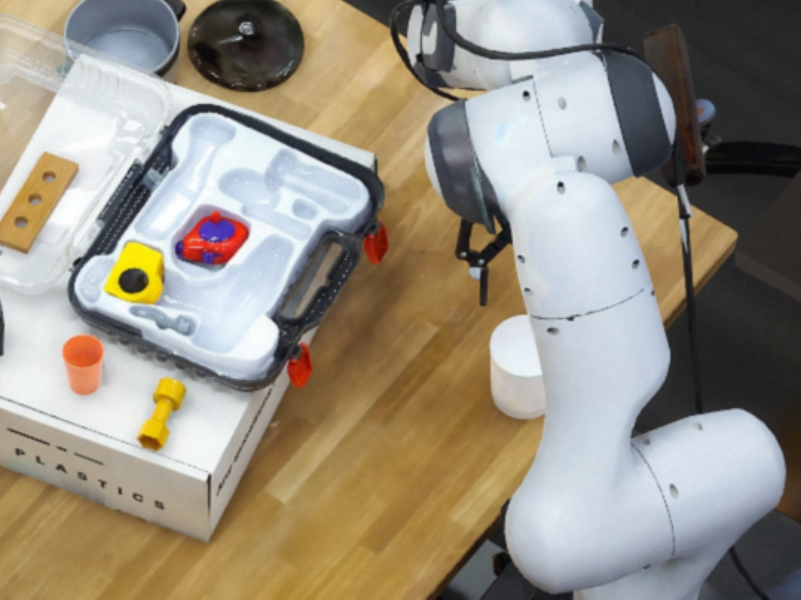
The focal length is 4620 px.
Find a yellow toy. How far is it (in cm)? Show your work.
Position in the image: (143, 272)
Edges: (114, 264), (161, 285)
Size in pixels = sqrt((161 - 114)^2 + (285 - 264)^2) = 51 px
Actual size: about 5.2 cm
Depth = focal length * actual size / size in pixels = 4620 * 5.2 / 51 = 471.1 cm
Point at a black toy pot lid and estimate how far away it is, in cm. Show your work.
Position in the image: (223, 42)
Edges: (187, 43), (304, 43)
Size in pixels = 304 - 187 = 117 px
Actual size: about 12.2 cm
Depth = focal length * actual size / size in pixels = 4620 * 12.2 / 117 = 481.7 cm
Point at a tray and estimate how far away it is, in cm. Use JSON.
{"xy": [268, 260], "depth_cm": 450.1}
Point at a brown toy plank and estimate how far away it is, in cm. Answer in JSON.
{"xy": [34, 186], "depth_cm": 457.3}
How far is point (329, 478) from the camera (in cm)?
452.1
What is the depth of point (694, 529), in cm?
399.3
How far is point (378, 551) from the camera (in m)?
4.472
